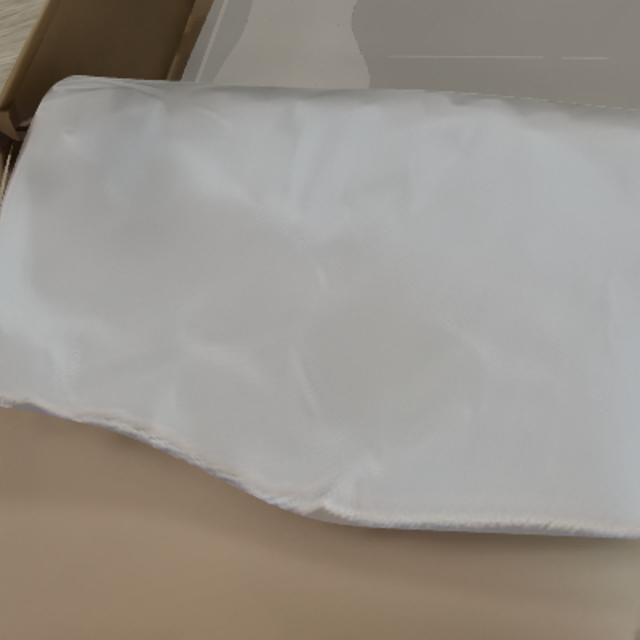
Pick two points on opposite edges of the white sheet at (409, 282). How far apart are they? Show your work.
Physical size ≈ 15.8 cm
Opposite edges: (359, 526), (449, 91)
Size in pixels = √((449 - 359)² + (526 - 91)²) = 444 px
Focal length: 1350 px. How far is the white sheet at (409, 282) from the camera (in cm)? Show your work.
Distance from the camera = focal length × physical size / size in pixels = 1350 × 15.8 / 444 = 48.0 cm
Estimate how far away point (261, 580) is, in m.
0.46
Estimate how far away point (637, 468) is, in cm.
41.9
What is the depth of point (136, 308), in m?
0.46
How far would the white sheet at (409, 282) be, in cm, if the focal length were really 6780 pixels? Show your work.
Distance from the camera = focal length × physical size / size in pixels = 6780 × 15.8 / 444 = 241.3 cm
